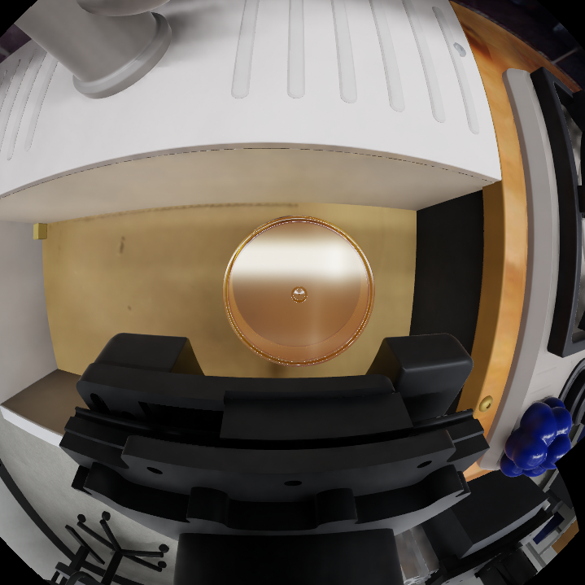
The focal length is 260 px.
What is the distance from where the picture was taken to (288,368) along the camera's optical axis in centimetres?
18.9

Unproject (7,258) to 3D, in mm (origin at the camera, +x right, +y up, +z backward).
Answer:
(-242, 27, -126)

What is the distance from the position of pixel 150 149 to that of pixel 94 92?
0.141 feet

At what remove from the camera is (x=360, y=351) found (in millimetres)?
187

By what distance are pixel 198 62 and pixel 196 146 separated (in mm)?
39

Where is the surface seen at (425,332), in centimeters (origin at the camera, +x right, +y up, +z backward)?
(9.1, -2.7, -16.2)

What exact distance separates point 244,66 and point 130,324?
0.194 meters

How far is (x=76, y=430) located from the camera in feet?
0.105

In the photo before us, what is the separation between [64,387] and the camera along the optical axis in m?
0.162

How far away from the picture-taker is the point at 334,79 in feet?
0.239

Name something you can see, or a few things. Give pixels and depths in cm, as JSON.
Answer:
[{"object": "blue fruit", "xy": [536, 448], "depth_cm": 6.9}]

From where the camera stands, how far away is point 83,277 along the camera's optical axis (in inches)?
6.93

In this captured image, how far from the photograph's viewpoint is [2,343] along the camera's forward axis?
11.9 centimetres

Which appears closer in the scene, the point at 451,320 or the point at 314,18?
the point at 314,18

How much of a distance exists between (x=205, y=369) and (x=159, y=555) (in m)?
1.609

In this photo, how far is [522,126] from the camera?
73 millimetres

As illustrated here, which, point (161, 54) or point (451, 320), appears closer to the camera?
point (161, 54)

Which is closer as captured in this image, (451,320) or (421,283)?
(451,320)
